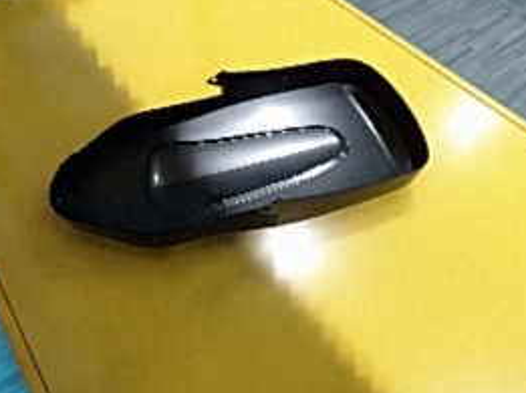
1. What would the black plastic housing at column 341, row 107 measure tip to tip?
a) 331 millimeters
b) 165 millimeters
a
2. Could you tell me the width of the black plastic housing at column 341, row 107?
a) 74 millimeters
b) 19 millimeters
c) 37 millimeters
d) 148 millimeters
d
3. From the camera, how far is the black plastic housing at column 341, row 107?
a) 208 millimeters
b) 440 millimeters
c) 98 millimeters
b
